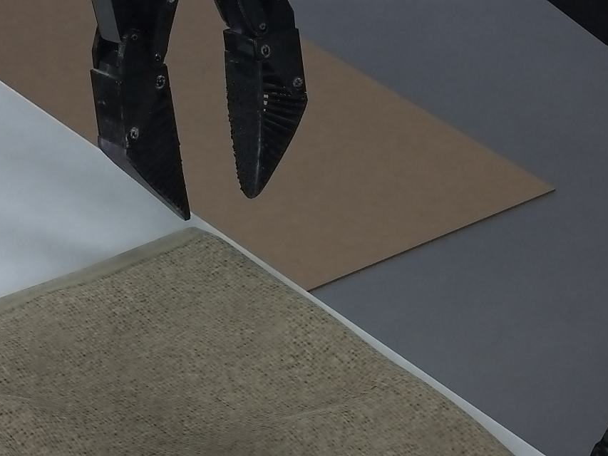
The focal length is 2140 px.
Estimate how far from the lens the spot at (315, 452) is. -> 0.85 m
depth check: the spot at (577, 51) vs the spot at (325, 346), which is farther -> the spot at (577, 51)
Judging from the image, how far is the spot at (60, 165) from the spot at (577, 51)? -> 1.92 m
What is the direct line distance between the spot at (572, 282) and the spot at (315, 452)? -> 1.60 m
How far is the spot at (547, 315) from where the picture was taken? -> 2.37 m
